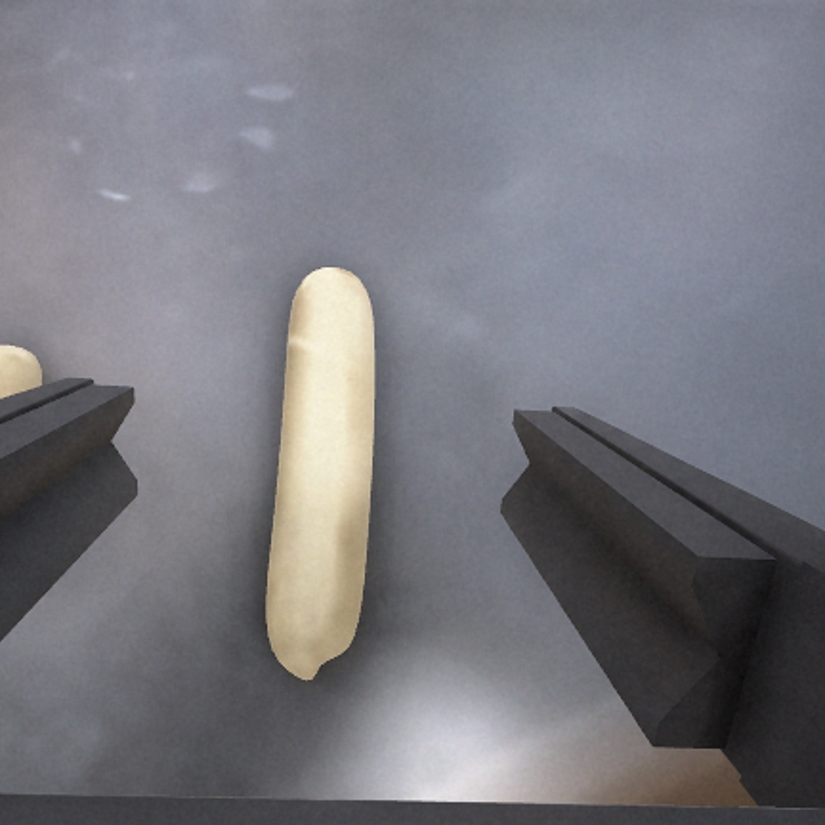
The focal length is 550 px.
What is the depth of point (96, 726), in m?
0.14
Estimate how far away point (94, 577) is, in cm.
14.9
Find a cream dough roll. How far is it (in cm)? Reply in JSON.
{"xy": [308, 592], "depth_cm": 13.1}
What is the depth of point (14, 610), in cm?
6.5
